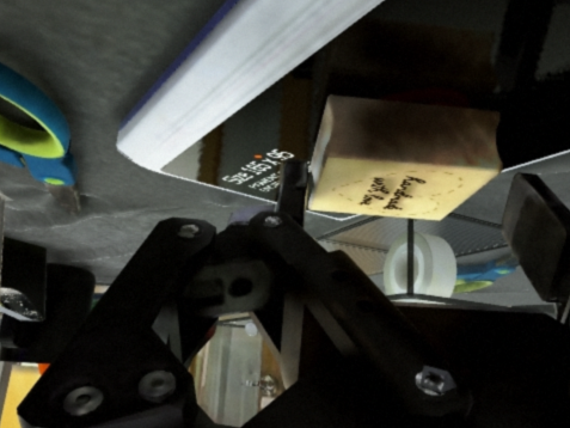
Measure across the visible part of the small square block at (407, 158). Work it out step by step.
Real size ≈ 5.8 cm
Endpoints: (314, 151), (503, 166)
Size in the image = √((503 − 314)² + (166 − 151)²) = 190 px
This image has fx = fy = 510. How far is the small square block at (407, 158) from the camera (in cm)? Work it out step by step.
Depth = focal length × real size ÷ size in the image = 510 × 5.8 ÷ 190 = 15.6 cm
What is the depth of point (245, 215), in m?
0.131
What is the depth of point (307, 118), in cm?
16.4
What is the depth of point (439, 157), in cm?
13.8
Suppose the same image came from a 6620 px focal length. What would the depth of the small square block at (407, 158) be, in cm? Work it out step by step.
Depth = focal length × real size ÷ size in the image = 6620 × 5.8 ÷ 190 = 202.1 cm
